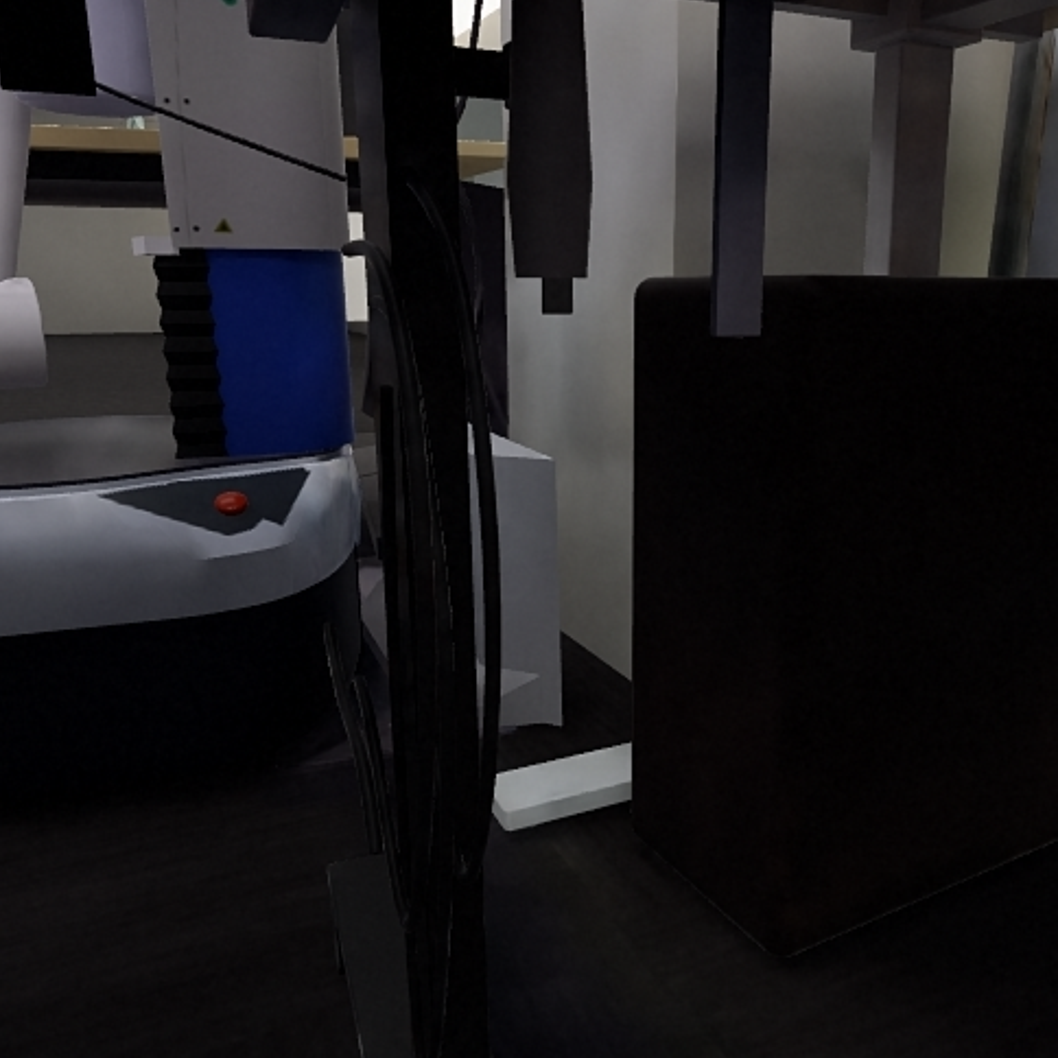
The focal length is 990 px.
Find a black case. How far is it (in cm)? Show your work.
Location: (930, 468)
Edge pixels: (905, 906), (912, 275)
Span in the image = sqrt((912 - 905)^2 + (906 - 275)^2) = 631 px
Physical span ≈ 52.5 cm
Distance = focal length * physical span / span in the image = 990 * 52.5 / 631 = 82.4 cm
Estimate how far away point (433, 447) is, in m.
0.40
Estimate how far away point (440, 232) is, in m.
0.32
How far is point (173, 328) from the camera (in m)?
1.05
